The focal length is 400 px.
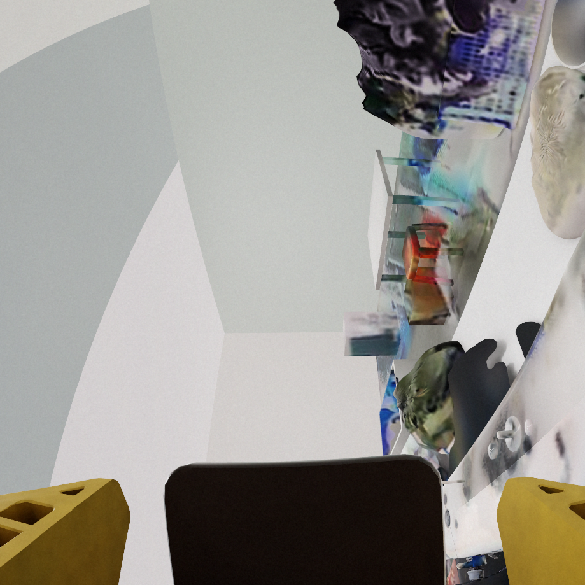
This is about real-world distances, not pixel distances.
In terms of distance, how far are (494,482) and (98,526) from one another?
0.824 feet

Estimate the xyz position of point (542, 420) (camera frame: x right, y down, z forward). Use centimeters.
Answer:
(13.4, 6.6, 17.8)

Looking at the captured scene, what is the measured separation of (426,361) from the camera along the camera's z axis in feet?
3.03

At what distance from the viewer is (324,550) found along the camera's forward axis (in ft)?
0.30

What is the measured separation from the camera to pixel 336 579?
0.09 m

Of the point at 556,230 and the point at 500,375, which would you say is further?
the point at 500,375

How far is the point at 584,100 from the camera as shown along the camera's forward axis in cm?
35.3

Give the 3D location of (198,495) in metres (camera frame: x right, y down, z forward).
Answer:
(-0.027, 0.054, 0.097)

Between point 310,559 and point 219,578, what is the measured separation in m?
0.03

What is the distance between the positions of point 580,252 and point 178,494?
0.19 metres

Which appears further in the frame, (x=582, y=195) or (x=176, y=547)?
(x=582, y=195)

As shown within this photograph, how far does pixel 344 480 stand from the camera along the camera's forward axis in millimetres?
96

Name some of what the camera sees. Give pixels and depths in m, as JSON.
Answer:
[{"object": "black smartphone", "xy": [317, 559], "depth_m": 0.090}]

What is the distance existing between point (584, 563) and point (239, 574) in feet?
0.28

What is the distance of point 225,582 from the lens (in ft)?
0.29

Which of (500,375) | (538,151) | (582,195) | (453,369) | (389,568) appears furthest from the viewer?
(453,369)

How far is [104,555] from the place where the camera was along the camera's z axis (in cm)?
7.2

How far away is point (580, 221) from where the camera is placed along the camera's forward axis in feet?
1.34
